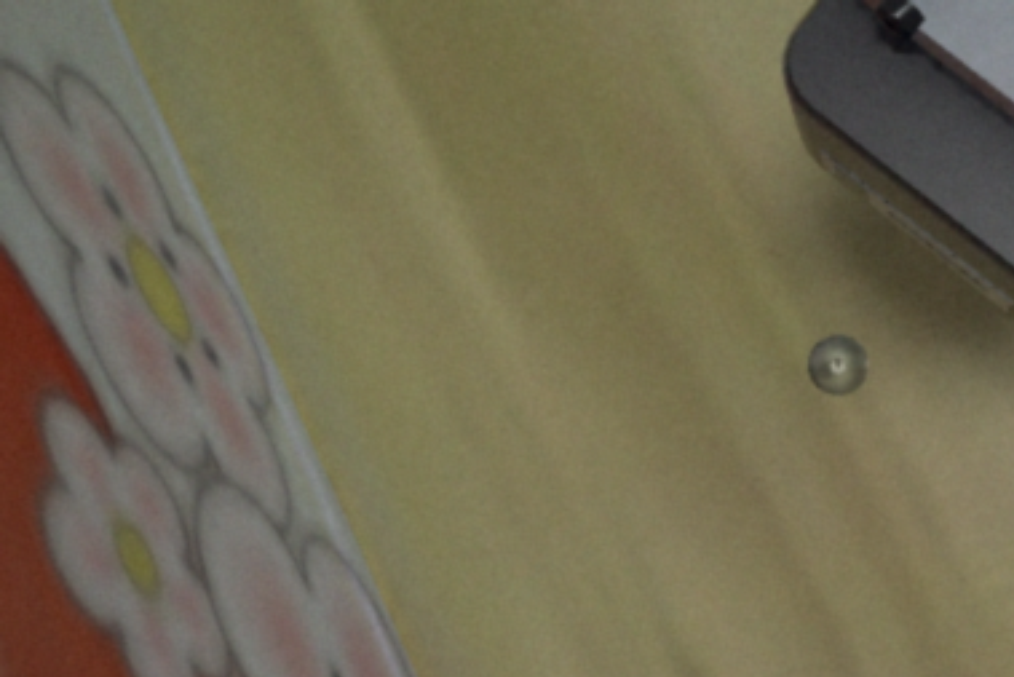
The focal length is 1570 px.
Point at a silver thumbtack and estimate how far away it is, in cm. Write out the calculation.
Position in the image: (830, 373)
Edge pixels: (816, 386), (858, 343)
Span in pixels = sqrt((858 - 816)^2 + (386 - 343)^2) = 60 px
Actual span ≈ 1.0 cm
Depth = focal length * actual span / span in pixels = 1570 * 1.0 / 60 = 26.2 cm
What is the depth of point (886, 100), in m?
0.149
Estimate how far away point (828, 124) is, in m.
0.150
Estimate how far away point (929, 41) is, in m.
0.143
